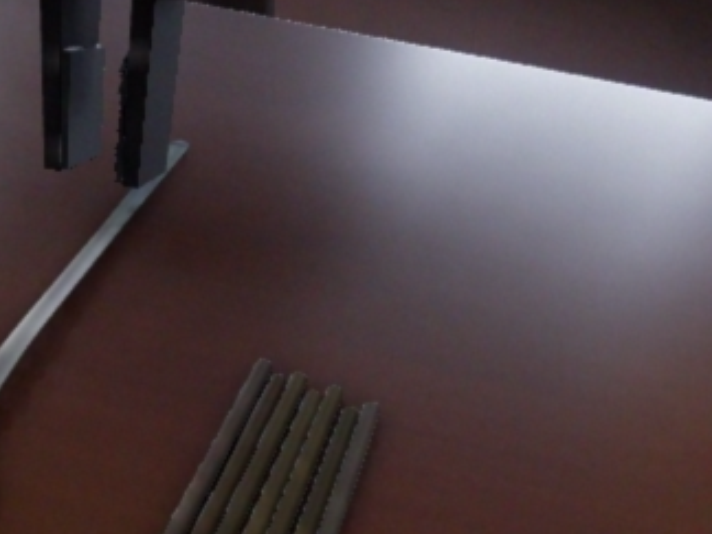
[request] Estimate the camera's range to the surface at column 315, row 97. [centimeters] Just the number.
[reply] 37.5
[request] If you measured straight from the surface at column 438, row 513 to the surface at column 669, row 106 with a ruler, what would you get in centimeters? Just the number.
[reply] 34.3
[request] Which one is farther, camera-wise: the surface at column 702, row 363 or the surface at column 330, row 482?
[reply] surface at column 702, row 363
